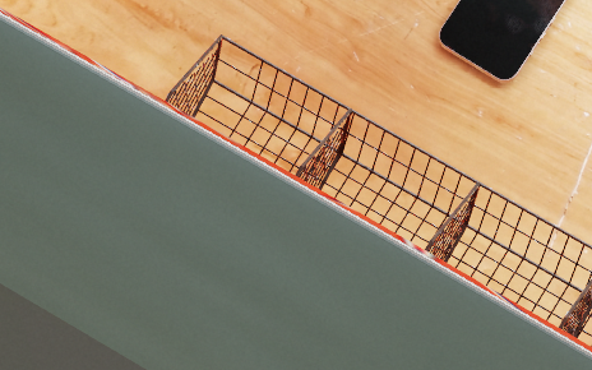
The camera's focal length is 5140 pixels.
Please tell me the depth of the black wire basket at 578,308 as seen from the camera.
Around 12.1 ft.
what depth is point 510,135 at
Around 13.4 ft.
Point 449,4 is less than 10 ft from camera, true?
No.
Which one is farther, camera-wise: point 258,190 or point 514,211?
Point 514,211.
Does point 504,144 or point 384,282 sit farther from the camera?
Point 504,144.
